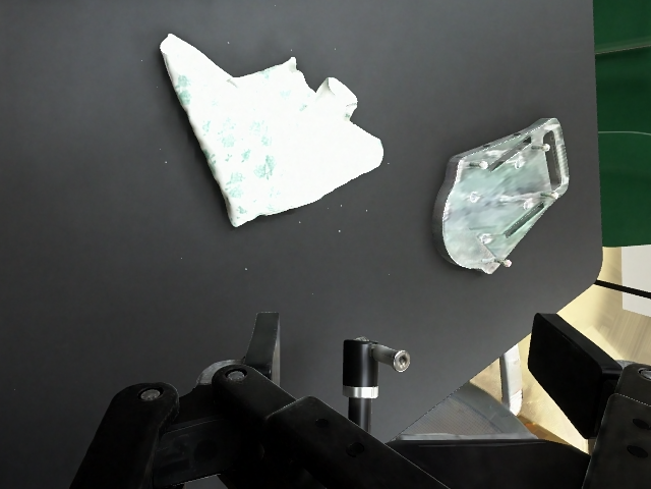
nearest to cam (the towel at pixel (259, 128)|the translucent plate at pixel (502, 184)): the towel
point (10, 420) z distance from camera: 0.408m
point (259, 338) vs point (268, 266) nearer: point (259, 338)
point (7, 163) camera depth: 0.371m
